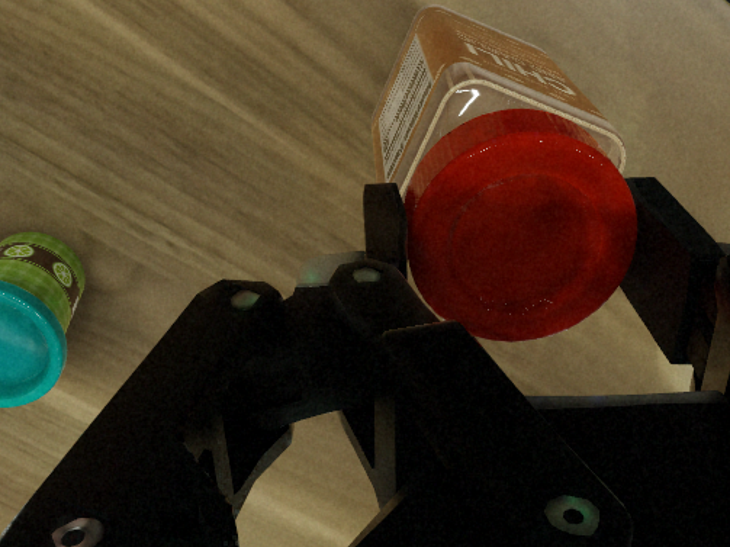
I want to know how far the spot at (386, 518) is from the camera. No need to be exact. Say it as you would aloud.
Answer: Three inches.
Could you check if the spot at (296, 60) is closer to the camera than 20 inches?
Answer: Yes.
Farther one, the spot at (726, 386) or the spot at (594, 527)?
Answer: The spot at (726, 386).
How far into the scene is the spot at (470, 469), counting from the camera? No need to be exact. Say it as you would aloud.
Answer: Three inches.
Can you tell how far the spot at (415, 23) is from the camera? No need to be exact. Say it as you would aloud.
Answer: Nine inches.
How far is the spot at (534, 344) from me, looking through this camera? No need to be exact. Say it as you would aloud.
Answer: Fourteen inches.
